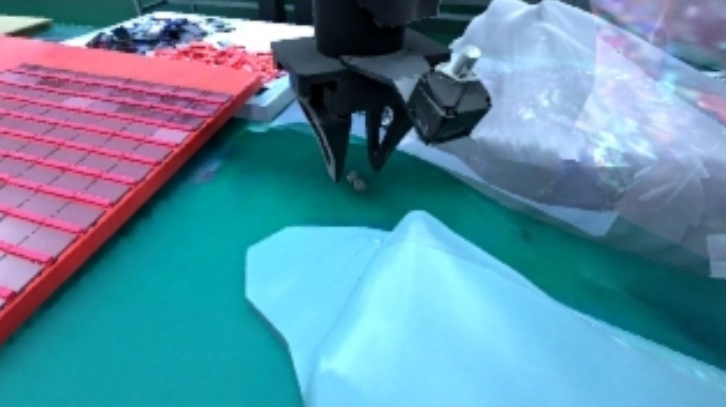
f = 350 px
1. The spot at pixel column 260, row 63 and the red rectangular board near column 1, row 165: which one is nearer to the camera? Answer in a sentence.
I'd say the red rectangular board near column 1, row 165.
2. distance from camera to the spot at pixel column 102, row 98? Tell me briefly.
32.2cm, roughly.
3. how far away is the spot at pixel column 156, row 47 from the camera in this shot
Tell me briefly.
Depth: 48.7cm.
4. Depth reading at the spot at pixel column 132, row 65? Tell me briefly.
About 38.1cm.
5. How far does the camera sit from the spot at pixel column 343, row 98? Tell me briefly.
19.9cm, roughly.
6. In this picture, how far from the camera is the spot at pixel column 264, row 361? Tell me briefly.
Maybe 18.8cm.
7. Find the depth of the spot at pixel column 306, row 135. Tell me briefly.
Approximately 35.5cm.
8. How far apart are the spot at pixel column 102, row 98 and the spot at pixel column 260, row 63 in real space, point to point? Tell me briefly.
Around 17.8cm, point to point.
